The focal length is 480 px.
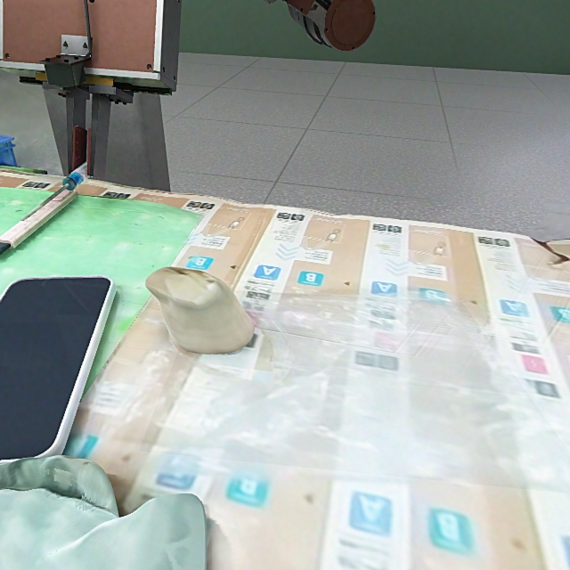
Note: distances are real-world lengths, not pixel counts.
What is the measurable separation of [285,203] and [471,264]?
1.807 m

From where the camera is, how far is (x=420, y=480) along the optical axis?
0.797 ft

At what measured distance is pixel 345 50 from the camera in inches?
24.64

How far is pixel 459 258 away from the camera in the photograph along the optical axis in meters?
0.425

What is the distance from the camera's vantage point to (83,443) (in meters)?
0.256

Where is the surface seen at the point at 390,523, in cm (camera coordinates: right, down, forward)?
(5.0, 11.2, 22.4)

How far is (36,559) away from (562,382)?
0.300 meters

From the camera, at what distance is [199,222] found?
46.5 centimetres

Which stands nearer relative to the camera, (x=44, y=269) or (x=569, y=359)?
(x=569, y=359)

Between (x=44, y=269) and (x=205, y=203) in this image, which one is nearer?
(x=44, y=269)

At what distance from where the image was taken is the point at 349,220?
1.581 feet

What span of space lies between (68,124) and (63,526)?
0.368 m

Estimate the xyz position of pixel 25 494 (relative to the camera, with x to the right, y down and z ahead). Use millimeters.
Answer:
(-108, 87, 197)

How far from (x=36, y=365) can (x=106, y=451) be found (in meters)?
0.076

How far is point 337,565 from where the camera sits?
0.208m

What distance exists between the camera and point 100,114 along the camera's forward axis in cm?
43.7

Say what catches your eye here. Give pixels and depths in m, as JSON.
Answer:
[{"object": "clear plastic bag", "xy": [345, 364], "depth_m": 0.304}]
